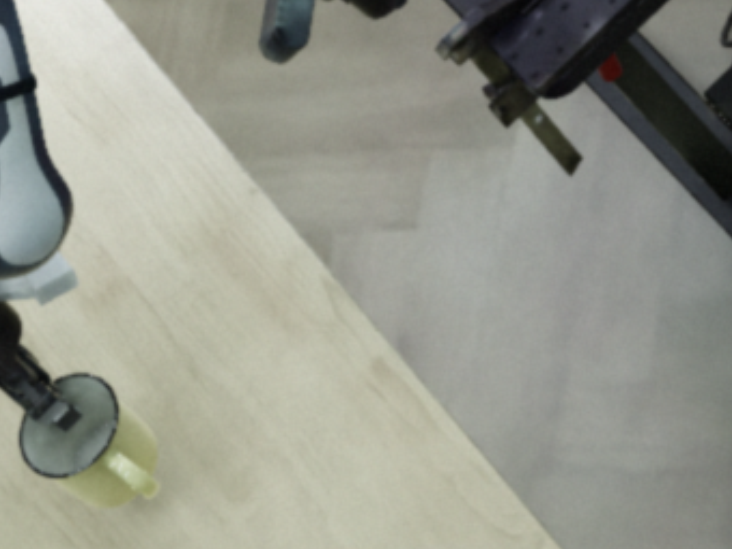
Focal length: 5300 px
Give me the range from the camera to the yellow mug at (x=113, y=444). [metres]
The depth is 4.43m.

Which object has the greater depth, the spot at (x=696, y=375) or the spot at (x=24, y=397)?
The spot at (x=696, y=375) is the farther one.

depth from camera for the spot at (x=362, y=119)
[metres]
Depth: 5.48m.

What's the straight distance from the yellow mug at (x=113, y=444) over to the spot at (x=35, y=50), in metres?
About 0.51m apart.

Distance of the spot at (x=35, y=50) from the lens, in metres?
About 4.80m from the camera.

the spot at (x=108, y=119) further than 2.7m from cam
Write 1 for yes and 0 for no.
1

camera to the spot at (x=13, y=416) distance pls
[metres]
I'd say 4.64m.

Let me know whether the spot at (x=78, y=136) is farther from the camera than 2m. Write 1 for yes and 0 for no.
1

